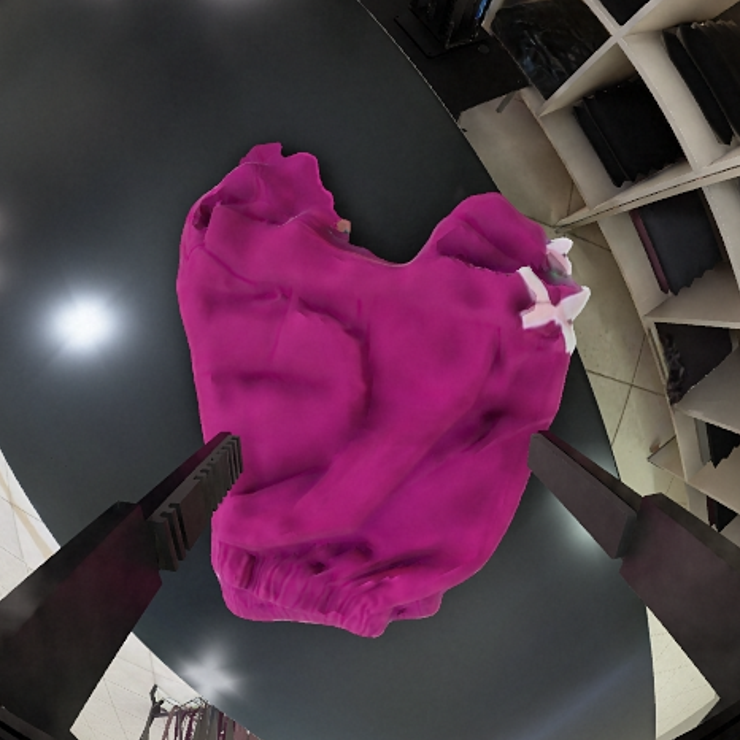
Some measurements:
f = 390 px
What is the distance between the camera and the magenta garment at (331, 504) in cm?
about 14.0 centimeters
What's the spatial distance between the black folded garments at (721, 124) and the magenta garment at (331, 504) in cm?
about 91.9 centimeters
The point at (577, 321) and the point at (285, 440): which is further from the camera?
the point at (577, 321)
